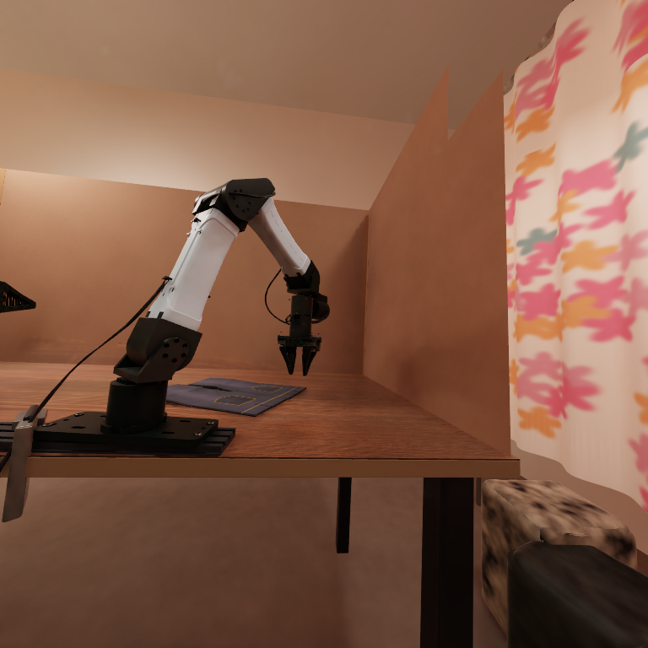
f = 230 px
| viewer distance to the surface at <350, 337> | 1.084 metres |
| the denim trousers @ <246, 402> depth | 0.505 metres |
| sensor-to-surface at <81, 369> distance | 0.843 metres |
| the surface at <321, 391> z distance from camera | 0.683 metres |
